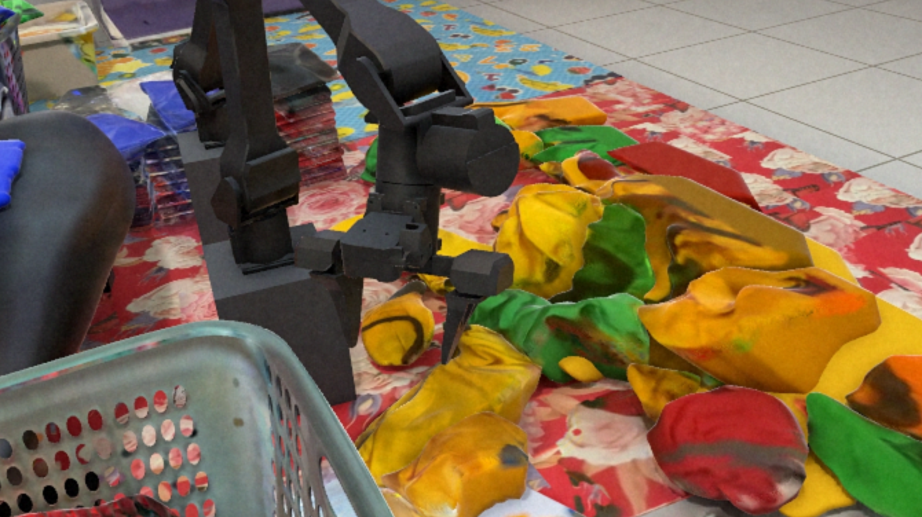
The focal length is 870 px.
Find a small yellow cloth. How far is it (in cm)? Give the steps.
Pixel: (398, 323)
Endpoints: (367, 352), (429, 309)
Size in pixels = sqrt((429 - 367)**2 + (352 - 309)**2) = 75 px
Physical size ~ 10.2 cm
Depth = focal length * physical size / size in pixels = 870 * 10.2 / 75 = 118.3 cm
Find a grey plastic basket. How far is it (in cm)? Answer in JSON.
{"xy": [245, 495], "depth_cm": 73.9}
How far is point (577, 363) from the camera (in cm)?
105.9
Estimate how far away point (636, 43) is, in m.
2.378
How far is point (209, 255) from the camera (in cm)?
105.4
